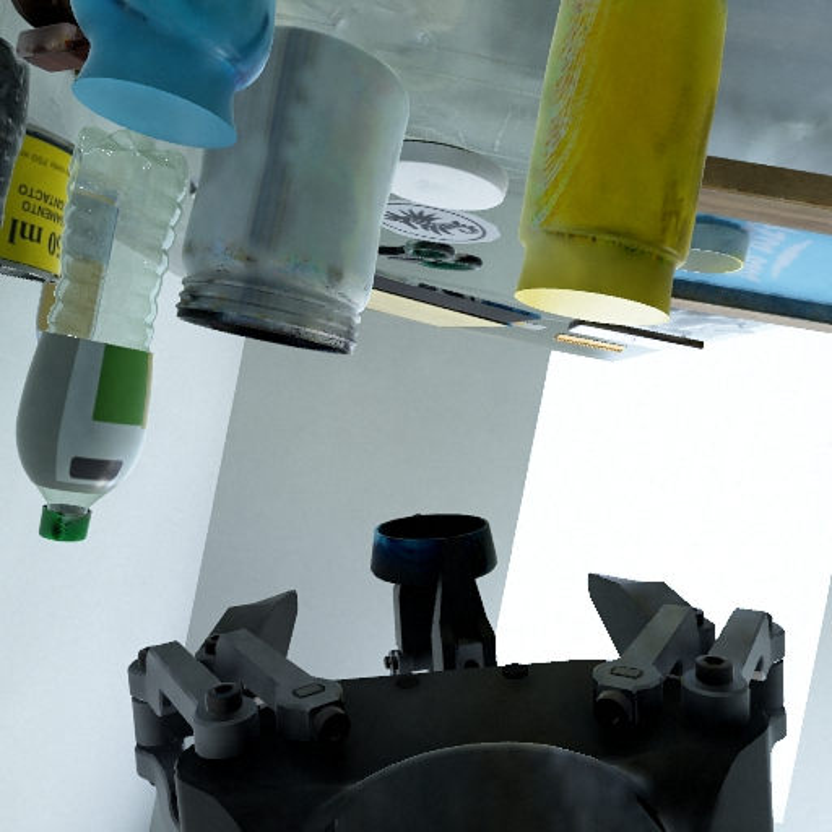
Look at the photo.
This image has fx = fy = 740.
Question: how far to the large clear bottle seen at (x=142, y=215) from gripper tips in each direction
No need to be exact.
Answer: 0.19m left; 0.17m up; 0.29m forward

Question: Horizontal and vertical move so the jaws point at the yellow jar seen at (x=621, y=246)? No need to be exact.
Answer: 0.06m right; 0.11m up

Question: Which way should I jog the tool to line it up with the spot at pixel (x=21, y=108), left or right?
Answer: Left

Question: Is the yellow jar seen at (x=621, y=246) still farther away than 0.02m along the line the tool tip is pointing? Reply YES or NO.
Answer: NO

Question: Tell me whether the spot at pixel (x=663, y=114) is left or right of the end effector.
Answer: Right

Question: How far must the end effector move forward until its tips are level with the spot at pixel (x=64, y=382)? No need to be exact.
Answer: Approximately 0.27m

Question: Which way should the end effector shift to line up with the spot at pixel (x=64, y=382), left or right?
Answer: Left

